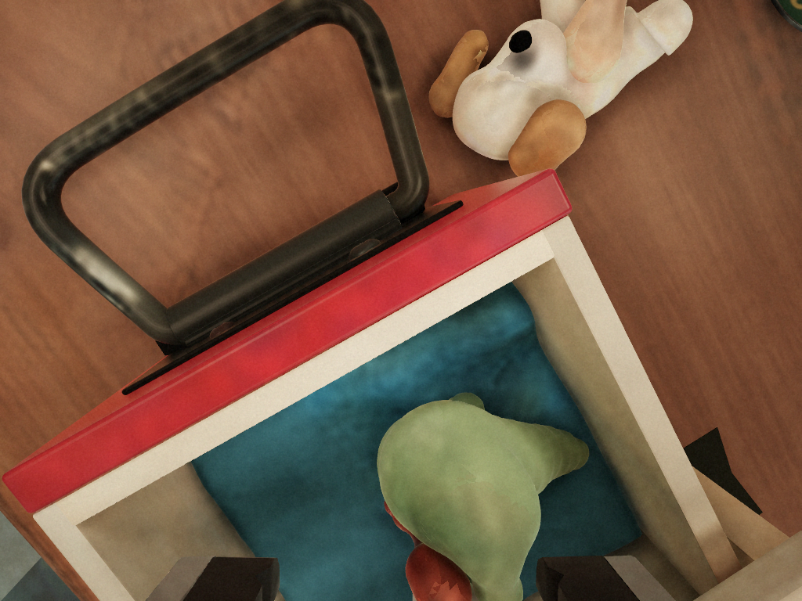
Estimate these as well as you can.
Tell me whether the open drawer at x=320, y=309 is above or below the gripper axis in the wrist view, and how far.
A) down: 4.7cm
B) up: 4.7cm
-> B
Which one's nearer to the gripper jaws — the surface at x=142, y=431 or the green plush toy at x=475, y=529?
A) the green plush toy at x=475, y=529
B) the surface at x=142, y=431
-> A
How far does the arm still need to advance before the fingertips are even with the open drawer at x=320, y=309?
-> 0.8cm.
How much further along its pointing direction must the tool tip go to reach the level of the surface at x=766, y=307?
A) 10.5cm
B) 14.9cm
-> A
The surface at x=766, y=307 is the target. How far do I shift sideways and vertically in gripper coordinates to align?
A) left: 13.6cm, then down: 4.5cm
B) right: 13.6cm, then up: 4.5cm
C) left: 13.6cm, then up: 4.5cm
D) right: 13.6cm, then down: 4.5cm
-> B
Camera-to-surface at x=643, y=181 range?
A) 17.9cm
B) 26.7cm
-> A
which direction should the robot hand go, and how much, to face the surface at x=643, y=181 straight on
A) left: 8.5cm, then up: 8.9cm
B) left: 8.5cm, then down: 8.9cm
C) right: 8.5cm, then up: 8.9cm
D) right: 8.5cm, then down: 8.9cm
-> C
